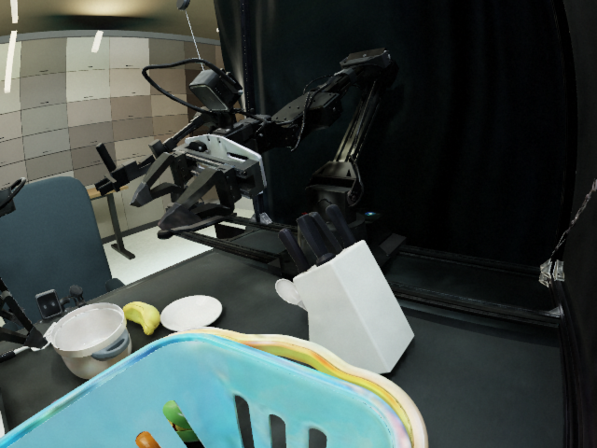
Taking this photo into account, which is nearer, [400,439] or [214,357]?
[400,439]

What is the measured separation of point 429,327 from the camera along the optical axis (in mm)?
367

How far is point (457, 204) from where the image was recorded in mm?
517

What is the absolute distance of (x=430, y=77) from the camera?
1.658 ft

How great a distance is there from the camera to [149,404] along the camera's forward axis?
16.1 centimetres

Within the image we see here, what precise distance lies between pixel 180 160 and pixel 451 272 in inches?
19.84

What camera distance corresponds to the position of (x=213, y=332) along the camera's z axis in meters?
0.203

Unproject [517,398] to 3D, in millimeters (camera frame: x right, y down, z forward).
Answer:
(235, 187, 218)

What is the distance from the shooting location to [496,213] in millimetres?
469

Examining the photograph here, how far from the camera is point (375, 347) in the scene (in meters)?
0.276

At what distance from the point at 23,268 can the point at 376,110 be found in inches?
43.06

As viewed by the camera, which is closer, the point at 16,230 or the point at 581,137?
the point at 581,137

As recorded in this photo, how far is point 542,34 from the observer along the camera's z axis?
0.317 metres

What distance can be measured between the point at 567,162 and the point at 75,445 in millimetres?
676

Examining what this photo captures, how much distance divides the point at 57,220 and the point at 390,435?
1.052 metres

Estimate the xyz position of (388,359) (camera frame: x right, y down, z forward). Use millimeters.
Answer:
(94, 142, 278)

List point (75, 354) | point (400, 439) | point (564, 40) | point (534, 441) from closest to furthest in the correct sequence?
point (400, 439) < point (534, 441) < point (75, 354) < point (564, 40)
